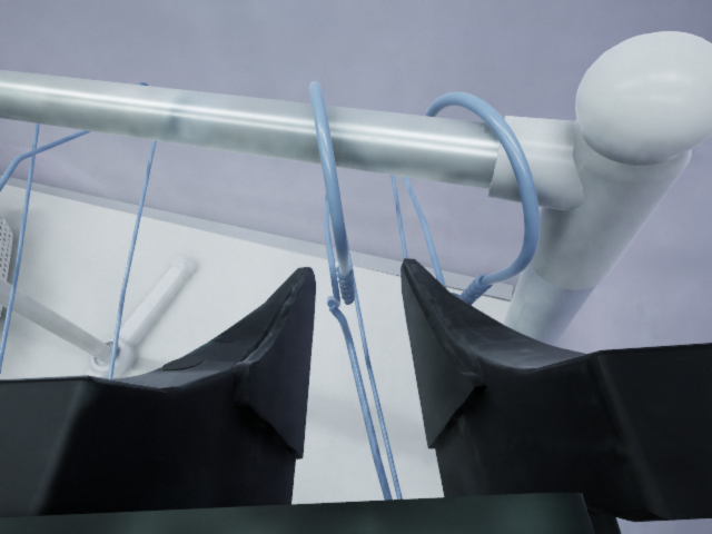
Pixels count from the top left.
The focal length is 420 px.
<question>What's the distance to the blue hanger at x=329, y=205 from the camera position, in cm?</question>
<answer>about 10 centimeters</answer>
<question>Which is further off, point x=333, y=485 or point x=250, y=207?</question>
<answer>point x=250, y=207</answer>
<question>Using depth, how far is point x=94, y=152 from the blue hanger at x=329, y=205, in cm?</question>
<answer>about 75 centimeters</answer>
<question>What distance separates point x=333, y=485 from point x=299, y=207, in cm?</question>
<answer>about 39 centimeters</answer>
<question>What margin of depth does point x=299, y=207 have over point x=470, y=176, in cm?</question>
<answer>about 54 centimeters</answer>
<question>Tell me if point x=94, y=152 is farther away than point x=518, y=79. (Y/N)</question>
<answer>Y</answer>
